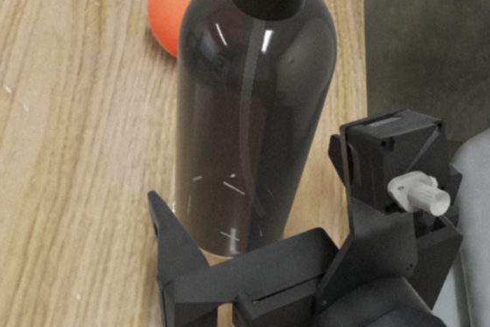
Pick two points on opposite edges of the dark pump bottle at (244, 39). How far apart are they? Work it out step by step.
Physical size: about 6.2 cm
Endpoints: (179, 27), (336, 57)
Size in the image = sqrt((336 - 179)^2 + (57 - 27)^2) = 160 px
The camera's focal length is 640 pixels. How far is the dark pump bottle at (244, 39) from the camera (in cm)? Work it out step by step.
Distance from the camera = focal length * physical size / size in the image = 640 * 6.2 / 160 = 24.8 cm
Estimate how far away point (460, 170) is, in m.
0.713
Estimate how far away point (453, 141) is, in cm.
161.8
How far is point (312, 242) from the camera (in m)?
0.257
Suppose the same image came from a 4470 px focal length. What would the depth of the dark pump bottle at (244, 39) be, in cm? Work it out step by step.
Distance from the camera = focal length * physical size / size in the image = 4470 * 6.2 / 160 = 173.2 cm
